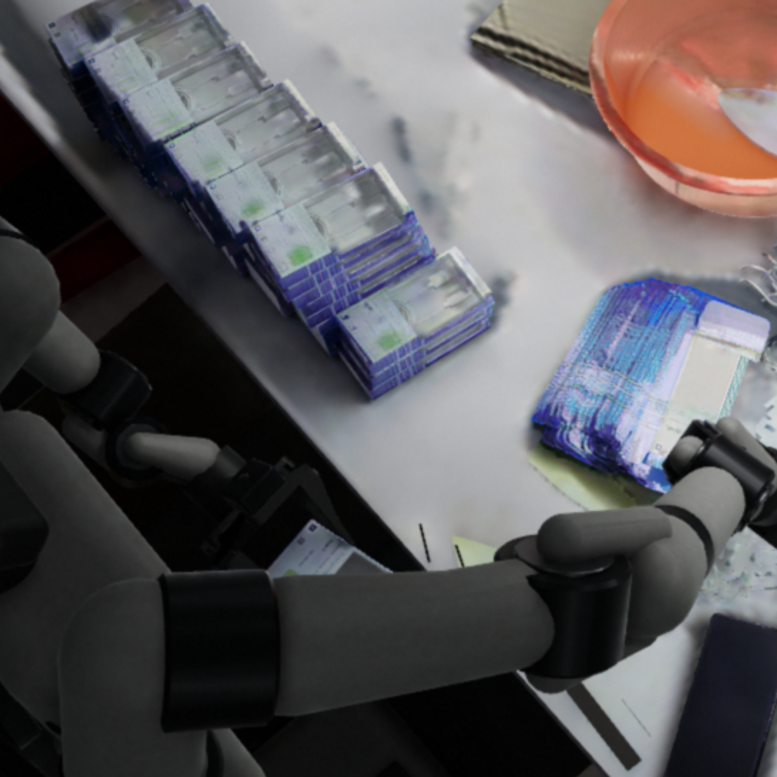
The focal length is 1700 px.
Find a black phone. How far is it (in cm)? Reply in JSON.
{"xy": [749, 698], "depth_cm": 151.8}
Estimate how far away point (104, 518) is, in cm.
107.0
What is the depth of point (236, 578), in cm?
96.0
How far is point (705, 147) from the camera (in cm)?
185.5
